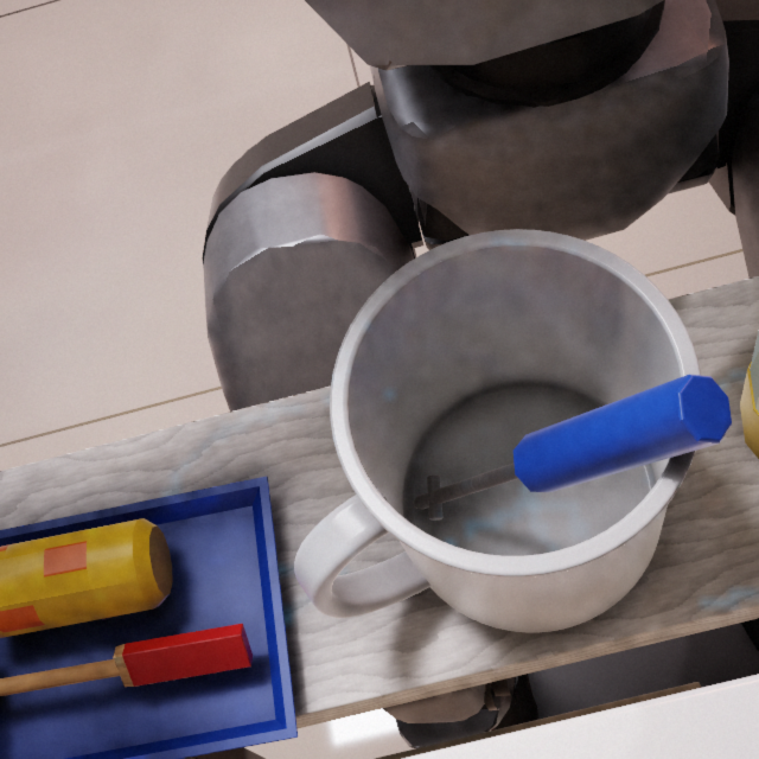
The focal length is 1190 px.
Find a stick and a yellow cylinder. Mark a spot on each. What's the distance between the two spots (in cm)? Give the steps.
Stick: at (171, 665), depth ≈ 34.2 cm
Yellow cylinder: at (94, 579), depth ≈ 34.4 cm
Gap in the image plane ≈ 3.3 cm
Depth gap = 34.4 − 34.2 = 0.2 cm
Distance = √(gap in the image plane² + depth gap²) = √(3.3² + 0.2²) = 3.3 cm
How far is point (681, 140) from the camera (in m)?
0.454
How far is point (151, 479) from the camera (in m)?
0.387
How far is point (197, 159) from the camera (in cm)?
137.5
